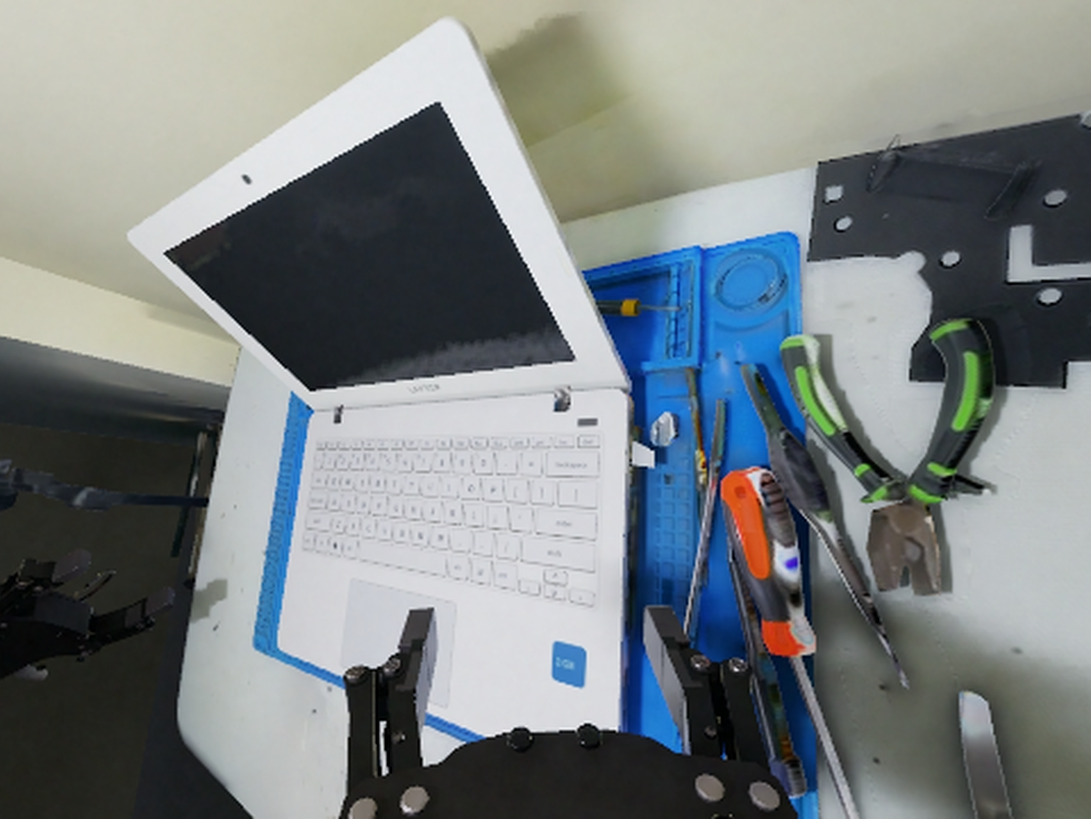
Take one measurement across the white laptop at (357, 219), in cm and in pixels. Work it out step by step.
Actual size: about 18.4 cm
Edge pixels: (290, 120), (479, 399)
Size in pixels = sqrt((479 - 290)^2 + (399 - 120)^2) = 337 px
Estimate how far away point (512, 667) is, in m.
0.28
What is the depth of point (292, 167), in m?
0.24
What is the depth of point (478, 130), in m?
0.19
